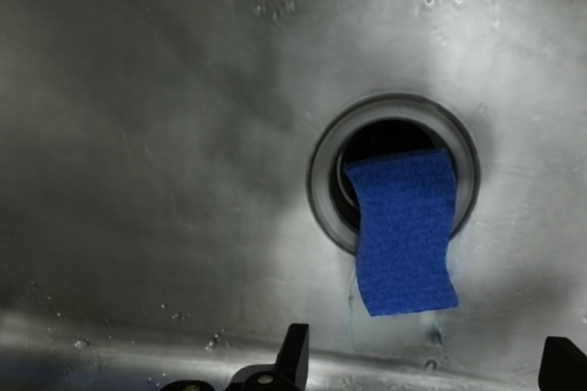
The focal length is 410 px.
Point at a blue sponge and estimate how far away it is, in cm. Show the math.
Location: (386, 196)
Edge pixels: (397, 152), (416, 312)
Size in pixels = sqrt((416 - 397)^2 + (312 - 152)^2) = 161 px
True size: about 11.4 cm
Depth = focal length * true size / size in pixels = 410 * 11.4 / 161 = 29.0 cm
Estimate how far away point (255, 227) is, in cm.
30.5
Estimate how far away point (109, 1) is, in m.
0.24
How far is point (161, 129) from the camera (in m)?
0.28
